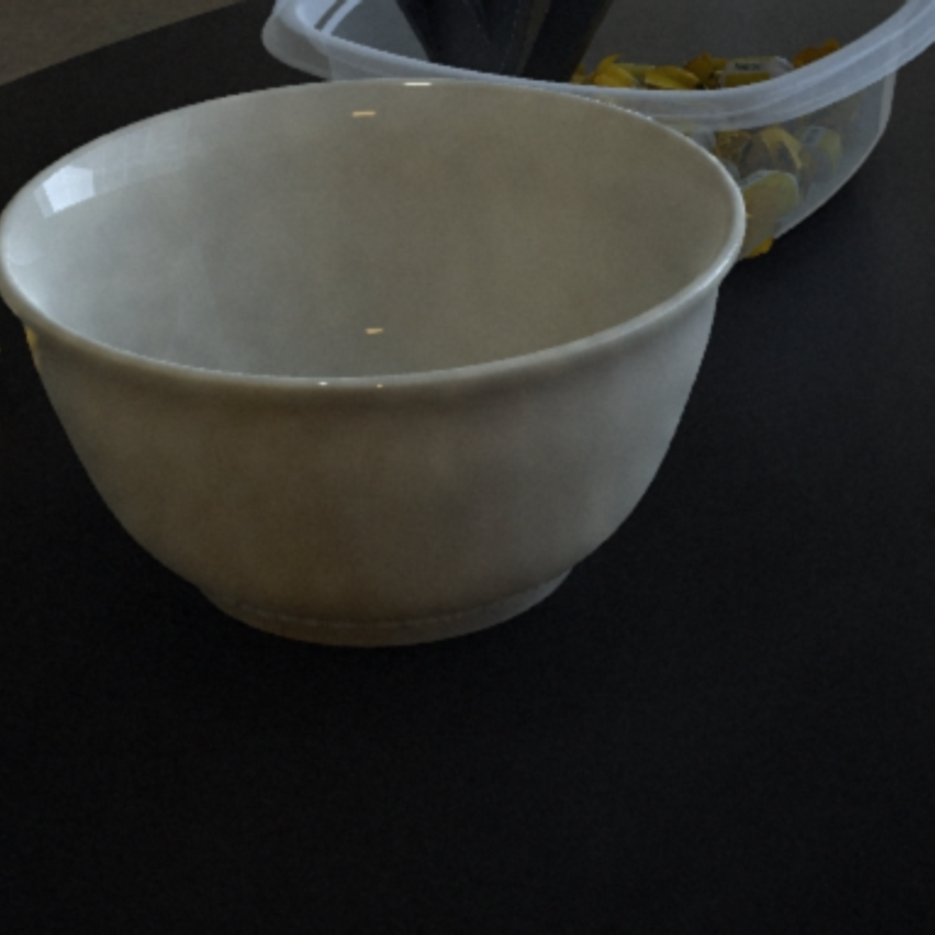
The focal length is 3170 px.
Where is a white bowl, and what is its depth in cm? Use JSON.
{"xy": [288, 327], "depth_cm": 76.0}
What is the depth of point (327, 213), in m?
0.758
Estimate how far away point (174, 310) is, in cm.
74.5
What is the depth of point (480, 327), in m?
0.757
